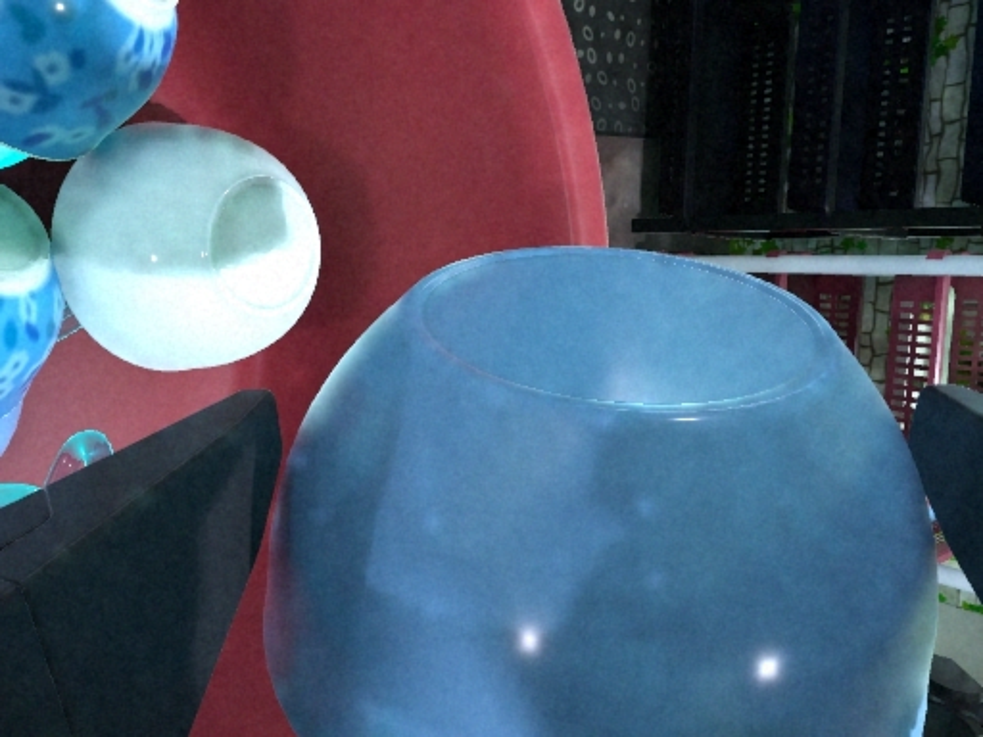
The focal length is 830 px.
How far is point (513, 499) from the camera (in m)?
0.082
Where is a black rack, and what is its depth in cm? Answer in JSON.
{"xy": [826, 127], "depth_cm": 117.8}
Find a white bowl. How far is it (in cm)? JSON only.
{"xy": [210, 246], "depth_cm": 23.5}
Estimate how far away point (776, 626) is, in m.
0.080
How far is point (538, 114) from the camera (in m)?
0.247
